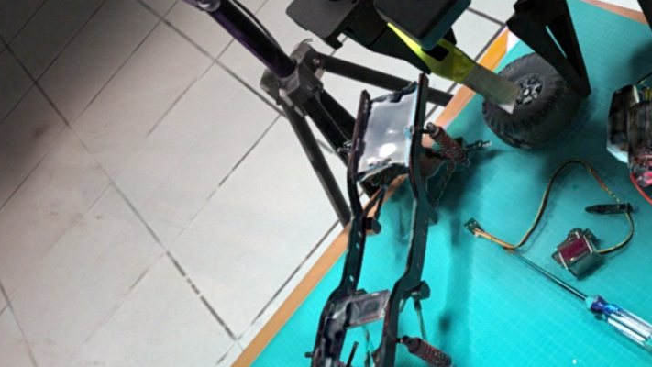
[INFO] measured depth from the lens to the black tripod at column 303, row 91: 1015 millimeters
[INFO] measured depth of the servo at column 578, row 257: 739 millimeters
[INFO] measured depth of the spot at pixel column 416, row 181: 814 millimeters
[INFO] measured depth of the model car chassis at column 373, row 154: 854 millimeters
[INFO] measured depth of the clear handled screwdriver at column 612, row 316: 699 millimeters
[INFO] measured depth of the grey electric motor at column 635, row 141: 738 millimeters
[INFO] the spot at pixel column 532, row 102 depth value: 825 millimeters
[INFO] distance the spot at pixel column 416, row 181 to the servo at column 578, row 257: 135 millimeters
